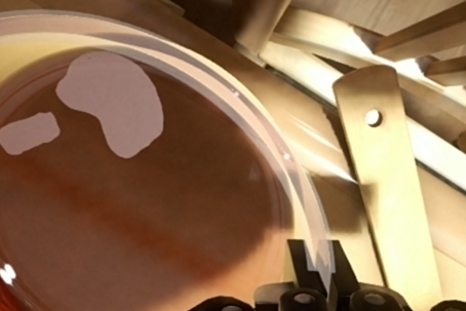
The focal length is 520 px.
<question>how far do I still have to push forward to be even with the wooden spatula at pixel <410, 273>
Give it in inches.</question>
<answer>2.2 in</answer>
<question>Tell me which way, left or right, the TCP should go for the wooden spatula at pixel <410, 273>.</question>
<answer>right</answer>
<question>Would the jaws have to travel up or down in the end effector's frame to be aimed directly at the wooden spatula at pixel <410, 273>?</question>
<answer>down</answer>
